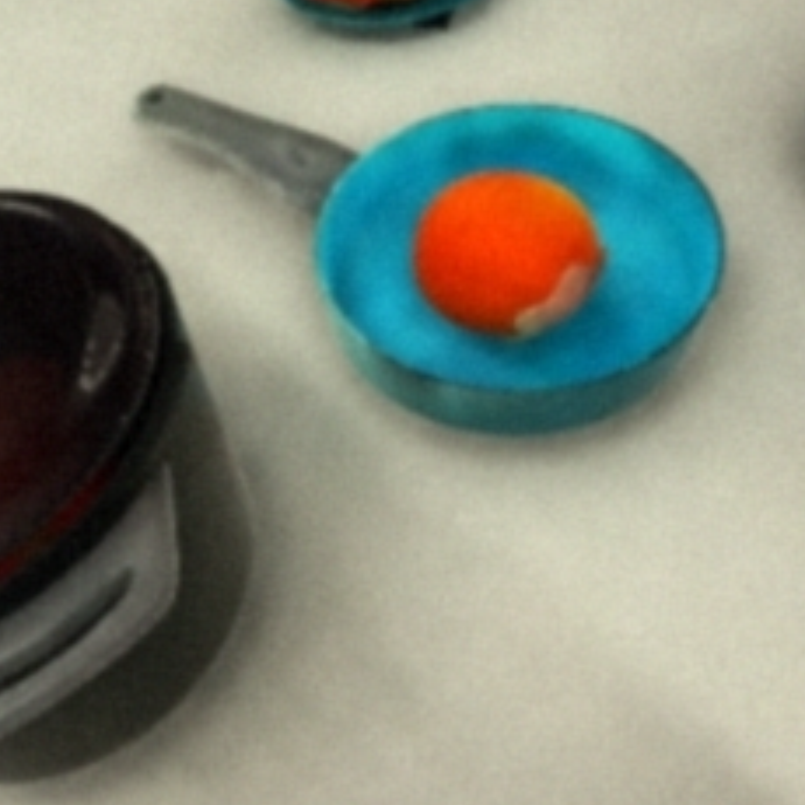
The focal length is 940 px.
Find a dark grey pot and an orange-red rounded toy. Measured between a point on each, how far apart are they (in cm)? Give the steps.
Dark grey pot: pixel (148, 561), depth ≈ 15.7 cm
Orange-red rounded toy: pixel (495, 267), depth ≈ 24.8 cm
Offset across the image ≈ 9.7 cm
Depth offset = 24.8 - 15.7 = 9.1 cm
Distance = √(offset across the image² + depth offset²) = √(9.7² + 9.1²) = 13.3 cm
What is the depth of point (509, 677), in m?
0.22
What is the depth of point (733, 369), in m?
0.27
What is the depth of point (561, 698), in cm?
21.9
